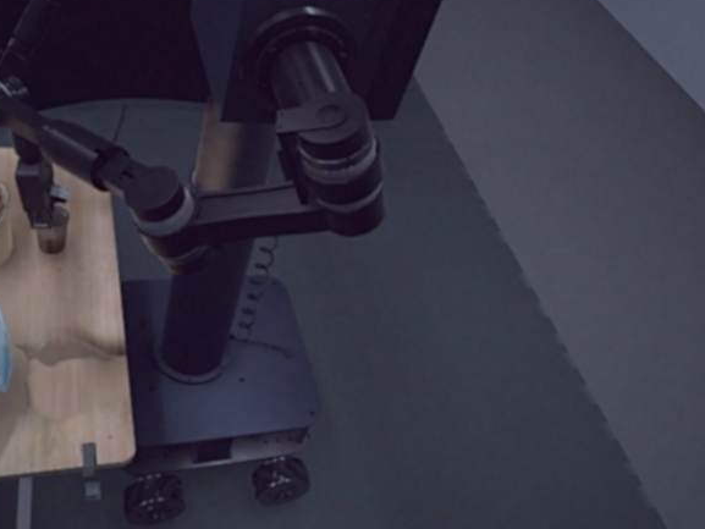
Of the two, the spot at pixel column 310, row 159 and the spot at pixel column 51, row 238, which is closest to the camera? spot at pixel column 310, row 159
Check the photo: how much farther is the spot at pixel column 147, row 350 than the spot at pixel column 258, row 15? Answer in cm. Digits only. 79.0
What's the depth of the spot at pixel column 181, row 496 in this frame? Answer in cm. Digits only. 167.3
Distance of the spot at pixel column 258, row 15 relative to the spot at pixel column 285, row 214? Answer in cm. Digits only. 27.9
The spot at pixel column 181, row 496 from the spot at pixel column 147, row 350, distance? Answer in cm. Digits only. 35.2
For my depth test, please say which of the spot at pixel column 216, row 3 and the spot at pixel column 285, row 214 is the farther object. spot at pixel column 216, row 3
